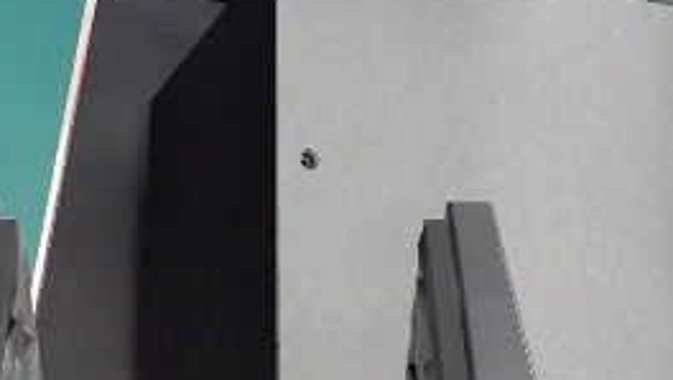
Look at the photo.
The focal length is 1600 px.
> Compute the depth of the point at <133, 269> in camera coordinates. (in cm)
121.3 cm
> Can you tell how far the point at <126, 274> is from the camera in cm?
120.9 cm
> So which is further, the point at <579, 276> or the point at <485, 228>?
the point at <579, 276>
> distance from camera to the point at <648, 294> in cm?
99.8 cm
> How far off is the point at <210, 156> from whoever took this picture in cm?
104.4 cm
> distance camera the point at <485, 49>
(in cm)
100.9 cm
